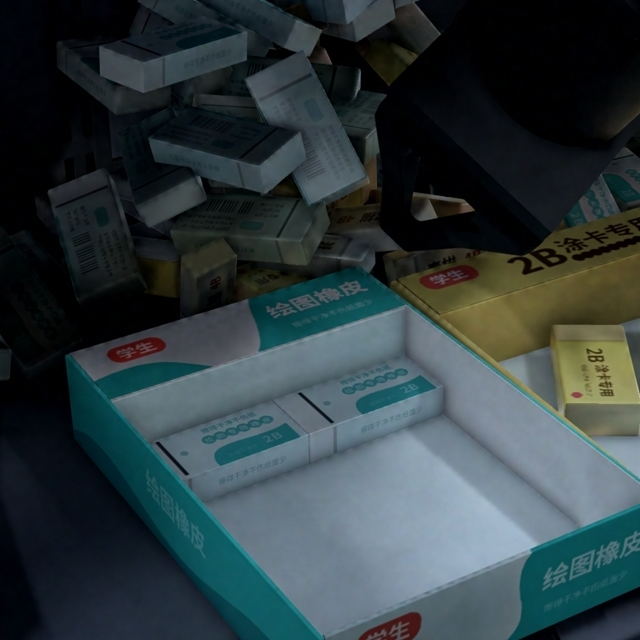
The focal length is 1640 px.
range to the boxed eraser located at (241,447): 20.9 inches
camera range to point (386,391): 21.9 inches
the boxed eraser located at (241,447) to point (265,188) dist: 4.0 inches
3D dist point (96,222) to point (120,260): 0.9 inches
d(point (304,392), point (386,391)): 1.1 inches
